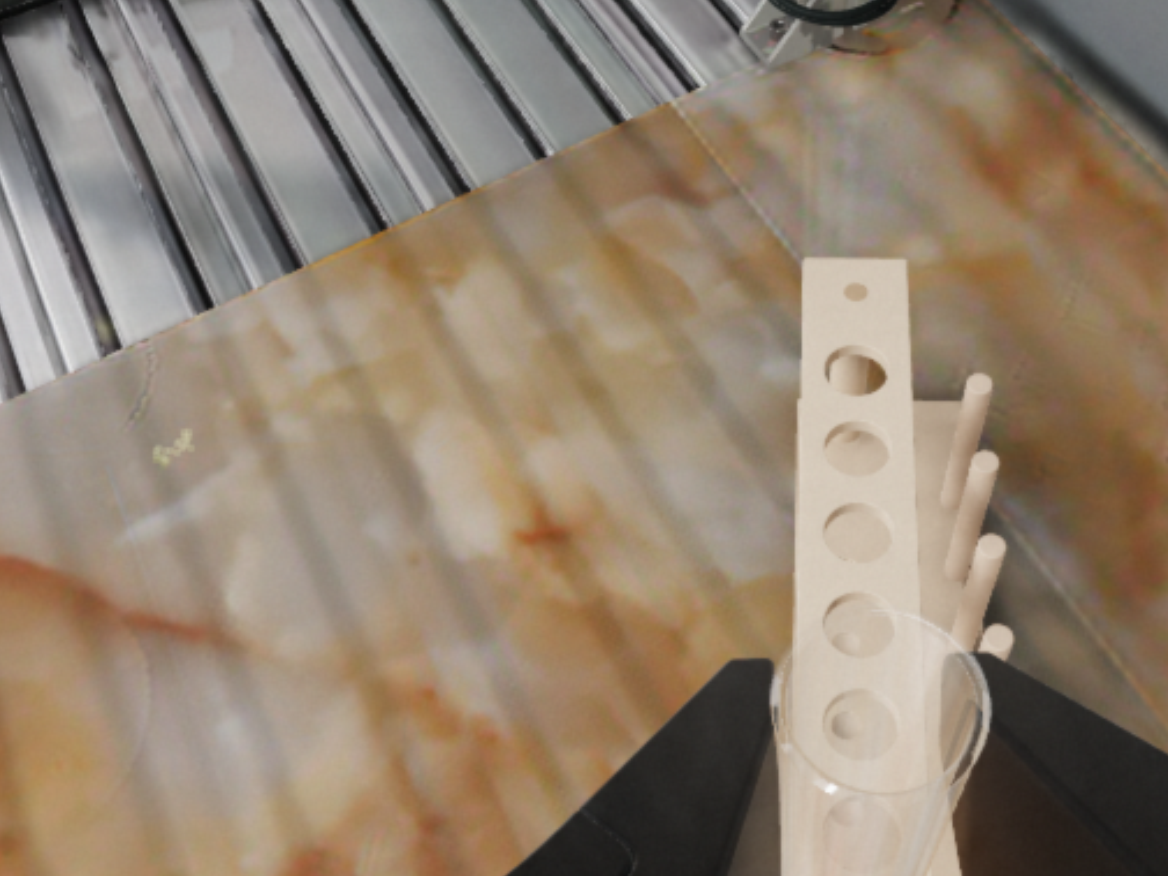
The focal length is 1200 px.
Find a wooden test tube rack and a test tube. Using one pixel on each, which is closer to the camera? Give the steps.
Wooden test tube rack: at (867, 534), depth ~ 42.8 cm
Test tube: at (881, 738), depth ~ 11.4 cm
Comparison: 11.4 < 42.8
Closer to the camera: test tube
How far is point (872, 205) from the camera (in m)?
0.518
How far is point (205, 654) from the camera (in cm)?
42.1
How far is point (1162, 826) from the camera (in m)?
0.071
